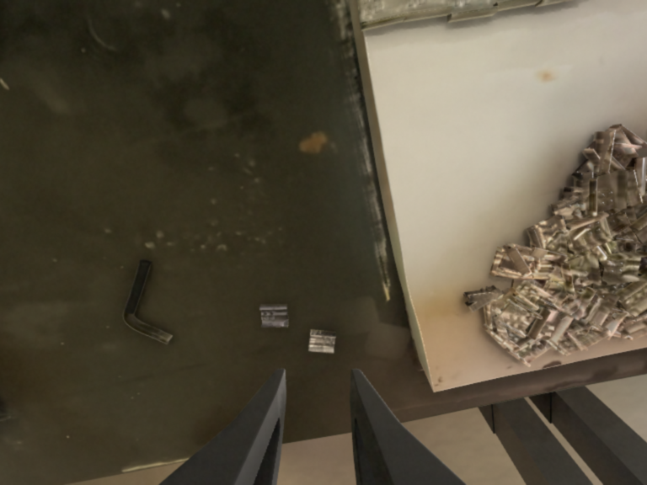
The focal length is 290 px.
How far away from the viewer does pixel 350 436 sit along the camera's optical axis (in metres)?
1.285

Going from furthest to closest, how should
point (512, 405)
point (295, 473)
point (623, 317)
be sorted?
1. point (295, 473)
2. point (512, 405)
3. point (623, 317)

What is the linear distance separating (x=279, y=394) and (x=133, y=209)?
12.1cm

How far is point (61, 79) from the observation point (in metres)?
0.129

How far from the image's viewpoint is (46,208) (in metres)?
0.147

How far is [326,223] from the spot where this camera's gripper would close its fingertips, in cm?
7.6

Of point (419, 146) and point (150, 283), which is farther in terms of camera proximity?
point (150, 283)

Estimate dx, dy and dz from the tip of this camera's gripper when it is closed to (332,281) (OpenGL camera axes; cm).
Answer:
(0.7, 2.9, -5.7)

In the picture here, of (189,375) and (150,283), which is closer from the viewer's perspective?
(150,283)

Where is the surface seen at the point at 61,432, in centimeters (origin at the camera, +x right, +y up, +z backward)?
(-17.8, -12.9, -19.6)

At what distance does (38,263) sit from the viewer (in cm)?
15.7

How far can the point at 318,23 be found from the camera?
12.2cm

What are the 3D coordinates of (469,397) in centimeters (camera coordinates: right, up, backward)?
(9.6, -10.1, -18.6)

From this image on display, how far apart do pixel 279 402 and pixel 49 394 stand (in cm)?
19.7

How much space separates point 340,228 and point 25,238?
16.7 cm

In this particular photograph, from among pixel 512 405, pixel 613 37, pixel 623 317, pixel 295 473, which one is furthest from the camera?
pixel 295 473

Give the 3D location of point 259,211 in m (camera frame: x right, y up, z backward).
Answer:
(-0.033, 0.016, -0.147)

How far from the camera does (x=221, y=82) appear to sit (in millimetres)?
129

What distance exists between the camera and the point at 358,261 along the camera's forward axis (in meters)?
0.156

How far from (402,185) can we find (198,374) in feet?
0.545

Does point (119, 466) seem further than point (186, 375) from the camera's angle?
Yes

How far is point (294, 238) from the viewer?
0.152m

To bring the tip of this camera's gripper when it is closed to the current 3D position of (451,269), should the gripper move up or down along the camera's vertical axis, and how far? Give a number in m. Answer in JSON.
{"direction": "up", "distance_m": 0.038}

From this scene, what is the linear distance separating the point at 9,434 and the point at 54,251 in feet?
0.493

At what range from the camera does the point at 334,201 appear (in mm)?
146

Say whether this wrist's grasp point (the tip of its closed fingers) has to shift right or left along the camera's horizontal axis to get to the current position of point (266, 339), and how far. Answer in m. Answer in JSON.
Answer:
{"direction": "left", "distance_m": 0.032}

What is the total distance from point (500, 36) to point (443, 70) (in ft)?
0.072
